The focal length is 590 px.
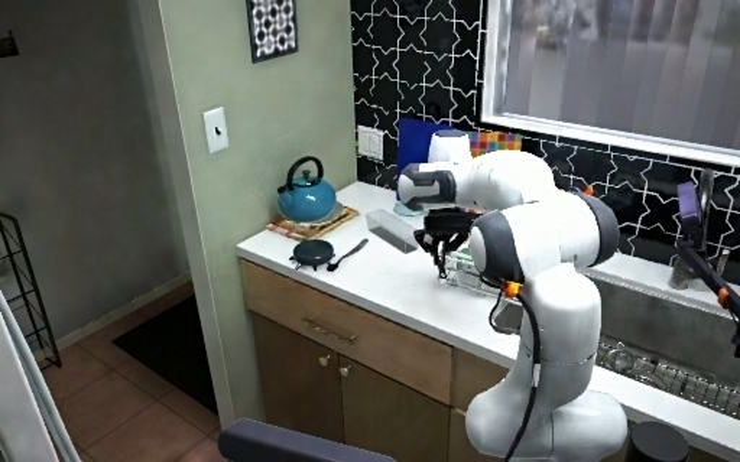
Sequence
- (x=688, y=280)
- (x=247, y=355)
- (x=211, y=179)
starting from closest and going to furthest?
1. (x=688, y=280)
2. (x=211, y=179)
3. (x=247, y=355)

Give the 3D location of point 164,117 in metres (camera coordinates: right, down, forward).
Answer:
(-0.587, -0.324, 1.692)

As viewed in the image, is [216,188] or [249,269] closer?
[216,188]

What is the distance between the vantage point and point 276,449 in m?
0.515

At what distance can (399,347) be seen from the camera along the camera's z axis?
5.406ft

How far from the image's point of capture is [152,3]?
4.999 feet

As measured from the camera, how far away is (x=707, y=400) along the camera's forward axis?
1.603 meters

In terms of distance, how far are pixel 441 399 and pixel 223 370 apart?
840mm

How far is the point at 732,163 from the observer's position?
61.42 inches

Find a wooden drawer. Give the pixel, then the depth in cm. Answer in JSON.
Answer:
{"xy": [359, 324], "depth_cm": 171.6}

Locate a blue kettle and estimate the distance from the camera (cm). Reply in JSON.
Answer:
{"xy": [320, 198], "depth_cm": 194.9}

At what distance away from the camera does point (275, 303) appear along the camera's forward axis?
1935 millimetres

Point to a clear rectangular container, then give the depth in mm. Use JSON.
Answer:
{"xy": [389, 234], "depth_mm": 1892}

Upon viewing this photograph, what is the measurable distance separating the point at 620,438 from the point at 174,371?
2282 mm

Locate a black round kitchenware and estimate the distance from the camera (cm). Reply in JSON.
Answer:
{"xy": [308, 249], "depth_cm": 185.6}

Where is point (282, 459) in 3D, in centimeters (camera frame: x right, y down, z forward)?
(-7.6, 19.8, 51.4)

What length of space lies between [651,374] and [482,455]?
54.5 cm

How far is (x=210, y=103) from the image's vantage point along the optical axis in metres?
1.720

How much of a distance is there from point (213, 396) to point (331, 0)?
172.5cm

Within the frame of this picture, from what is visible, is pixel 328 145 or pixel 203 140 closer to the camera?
pixel 203 140

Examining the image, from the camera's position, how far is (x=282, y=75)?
192.0cm
